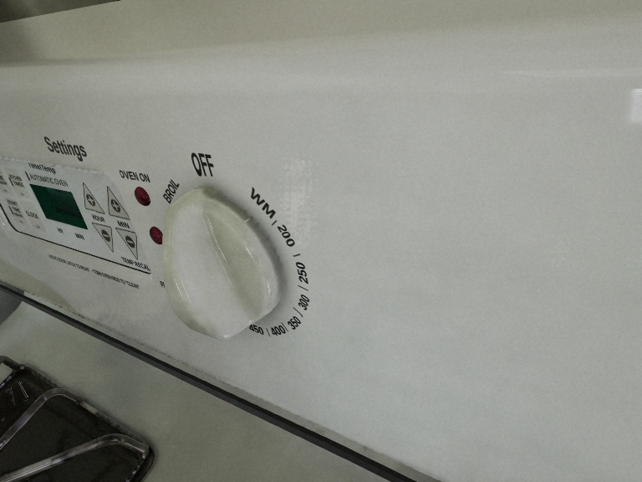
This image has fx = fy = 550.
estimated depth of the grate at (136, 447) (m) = 0.403
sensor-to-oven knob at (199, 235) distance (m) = 0.180
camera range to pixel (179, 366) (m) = 0.456
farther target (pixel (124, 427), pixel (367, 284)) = pixel (124, 427)
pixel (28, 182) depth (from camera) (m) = 0.292
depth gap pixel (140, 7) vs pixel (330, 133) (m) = 0.103
